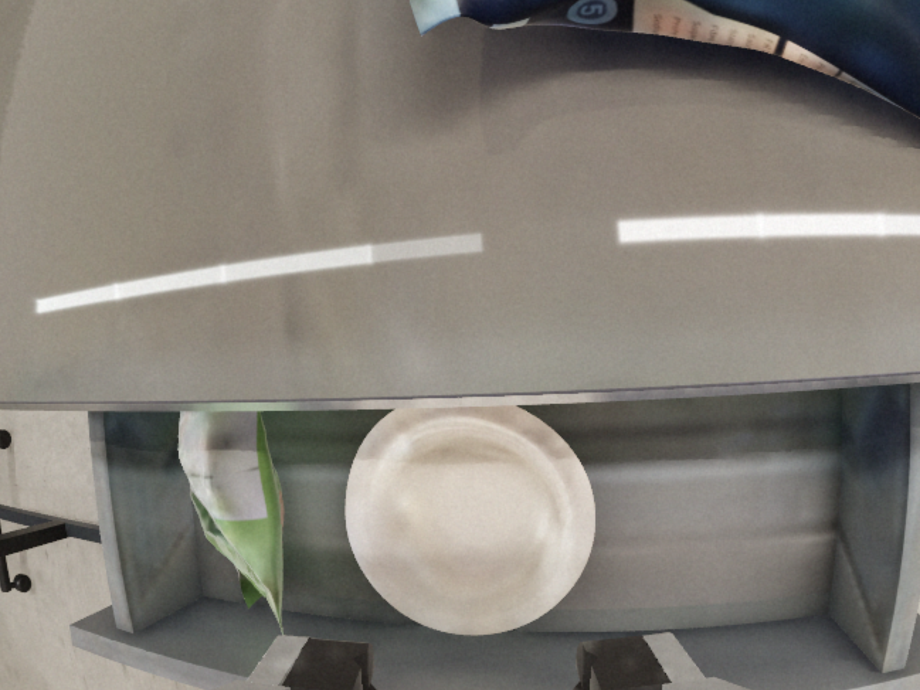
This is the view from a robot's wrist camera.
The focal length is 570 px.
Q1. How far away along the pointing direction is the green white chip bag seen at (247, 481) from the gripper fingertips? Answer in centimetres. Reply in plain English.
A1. 23.9 cm.

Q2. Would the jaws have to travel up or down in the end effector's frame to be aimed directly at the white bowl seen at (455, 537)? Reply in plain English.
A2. You'd move down.

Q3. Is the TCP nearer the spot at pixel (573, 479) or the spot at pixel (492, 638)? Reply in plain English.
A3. The spot at pixel (573, 479) — that one's closer.

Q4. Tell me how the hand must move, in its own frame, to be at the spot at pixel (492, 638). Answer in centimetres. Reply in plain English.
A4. In the gripper frame, the offset from the fingertips to the spot at pixel (492, 638) is 1.7 cm to the right, 14.1 cm down and 27.4 cm forward.

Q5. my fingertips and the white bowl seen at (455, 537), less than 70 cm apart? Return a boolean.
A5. true

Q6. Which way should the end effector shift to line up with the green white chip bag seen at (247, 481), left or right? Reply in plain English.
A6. Left.

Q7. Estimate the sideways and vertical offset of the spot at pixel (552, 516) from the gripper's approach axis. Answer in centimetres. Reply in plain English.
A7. To center the spot at pixel (552, 516) on the tool axis, the gripper moves 5.1 cm to the right and 4.9 cm down.

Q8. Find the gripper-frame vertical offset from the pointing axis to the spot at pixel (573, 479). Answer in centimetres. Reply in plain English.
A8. The gripper's vertical error to the spot at pixel (573, 479), expressed in its own frame, is 1.9 cm down.

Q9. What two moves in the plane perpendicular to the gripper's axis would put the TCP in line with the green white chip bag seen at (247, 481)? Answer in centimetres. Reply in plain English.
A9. It's 13.3 cm to the left and 2.5 cm down in the gripper's frame.

